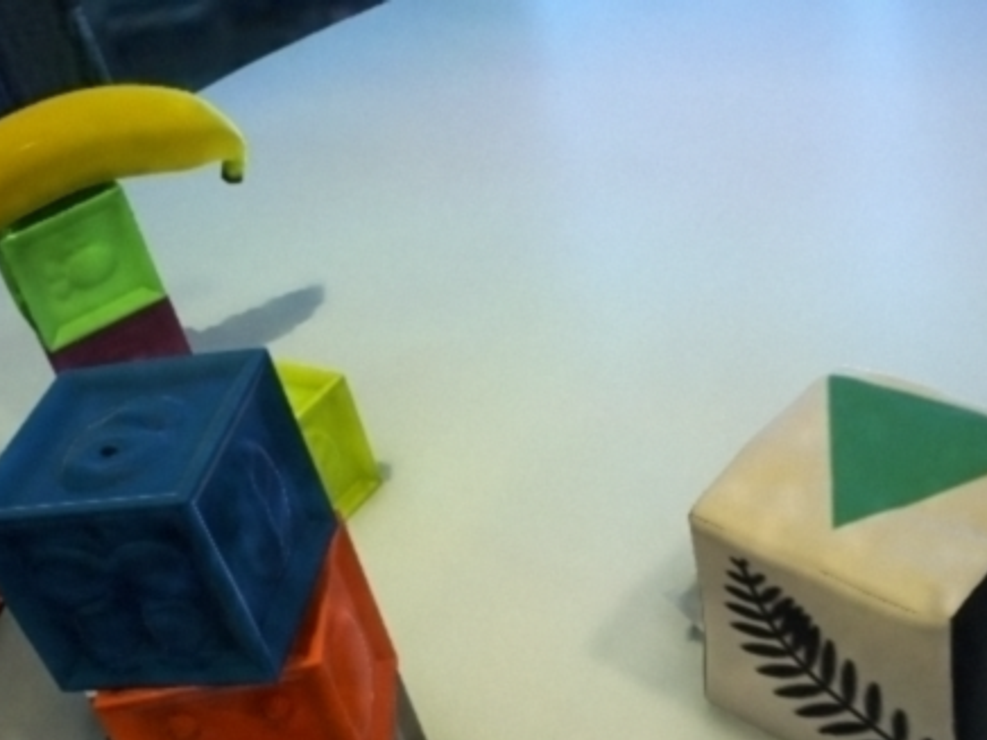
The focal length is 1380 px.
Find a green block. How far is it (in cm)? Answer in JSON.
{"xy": [48, 250], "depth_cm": 55.7}
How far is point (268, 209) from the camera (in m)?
0.772
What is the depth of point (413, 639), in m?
0.462
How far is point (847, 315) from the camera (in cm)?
55.5
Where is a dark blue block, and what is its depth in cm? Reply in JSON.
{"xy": [177, 528], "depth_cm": 28.1}
